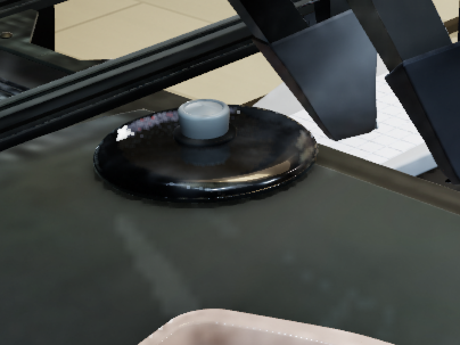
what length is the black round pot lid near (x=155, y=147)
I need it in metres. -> 0.114 meters
